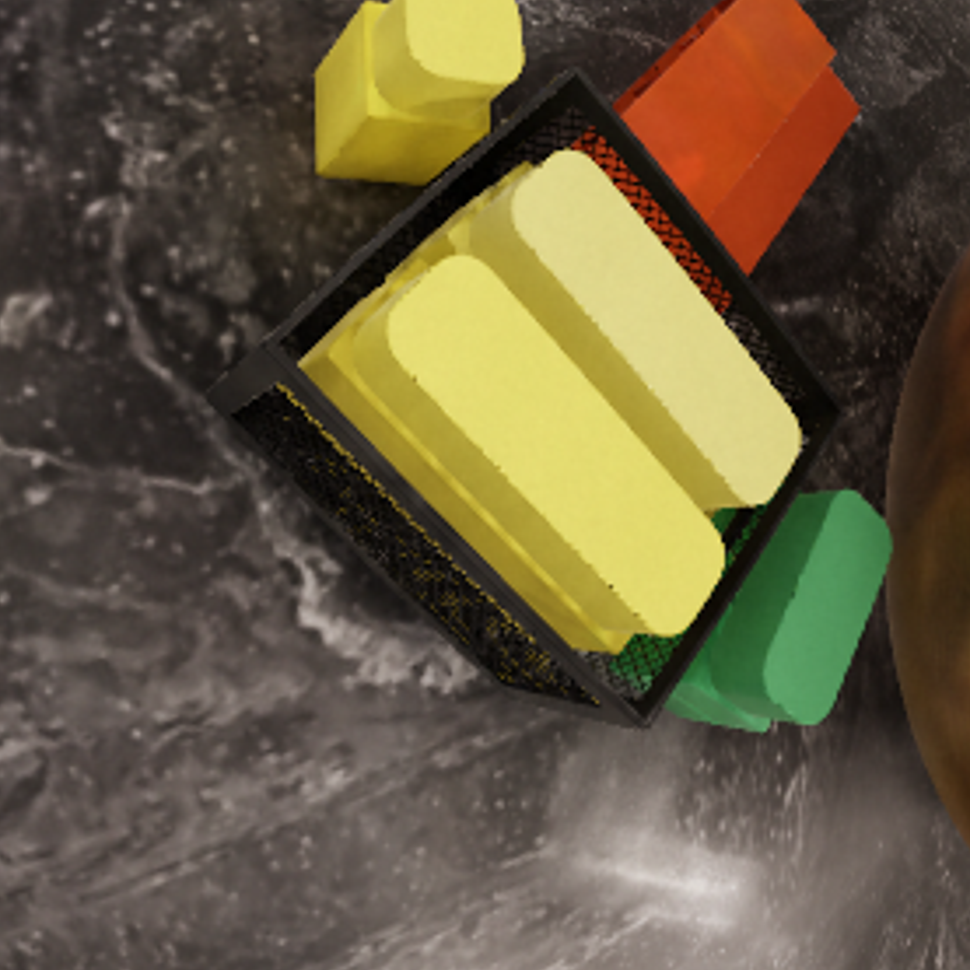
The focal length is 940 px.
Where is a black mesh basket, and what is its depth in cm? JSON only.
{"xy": [600, 695], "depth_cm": 18.7}
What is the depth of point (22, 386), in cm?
19.1
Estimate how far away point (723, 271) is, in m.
0.219
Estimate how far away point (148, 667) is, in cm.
19.7
